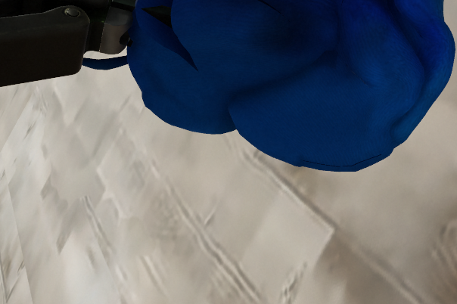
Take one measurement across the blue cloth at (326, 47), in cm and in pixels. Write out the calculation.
True size ≈ 14.1 cm
Endpoints: (145, 106), (443, 9)
Apparent size = √((443 - 145)² + (106 - 9)²) = 313 px
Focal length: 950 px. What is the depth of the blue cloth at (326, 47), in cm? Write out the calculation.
Depth = focal length × true size / apparent size = 950 × 14.1 / 313 = 42.8 cm
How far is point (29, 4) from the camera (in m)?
0.395
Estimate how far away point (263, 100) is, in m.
0.427
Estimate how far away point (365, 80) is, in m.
0.403
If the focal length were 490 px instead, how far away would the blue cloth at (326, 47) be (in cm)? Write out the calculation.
Depth = focal length × true size / apparent size = 490 × 14.1 / 313 = 22.1 cm
